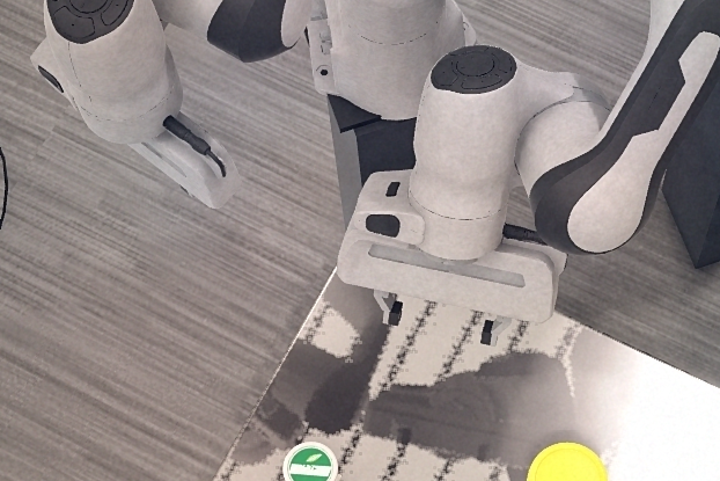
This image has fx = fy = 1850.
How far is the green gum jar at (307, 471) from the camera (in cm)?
178.3
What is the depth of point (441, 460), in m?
1.869
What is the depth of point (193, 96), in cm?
292.6
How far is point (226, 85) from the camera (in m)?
2.934
